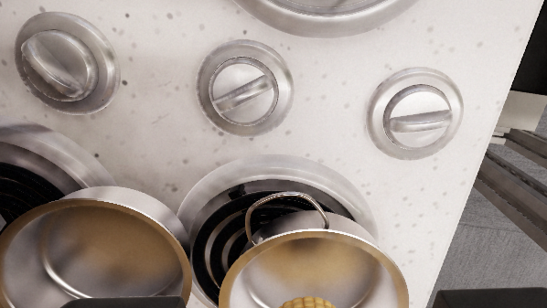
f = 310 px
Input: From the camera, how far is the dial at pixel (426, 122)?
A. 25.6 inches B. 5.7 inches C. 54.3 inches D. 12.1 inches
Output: B
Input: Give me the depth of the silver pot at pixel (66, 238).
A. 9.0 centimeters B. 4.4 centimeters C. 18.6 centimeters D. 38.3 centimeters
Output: C
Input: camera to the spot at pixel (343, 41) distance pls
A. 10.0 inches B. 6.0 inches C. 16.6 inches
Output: B
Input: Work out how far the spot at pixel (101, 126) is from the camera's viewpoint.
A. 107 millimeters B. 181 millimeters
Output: B
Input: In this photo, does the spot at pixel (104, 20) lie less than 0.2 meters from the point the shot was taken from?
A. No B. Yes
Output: B
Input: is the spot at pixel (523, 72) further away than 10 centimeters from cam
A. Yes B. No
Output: A
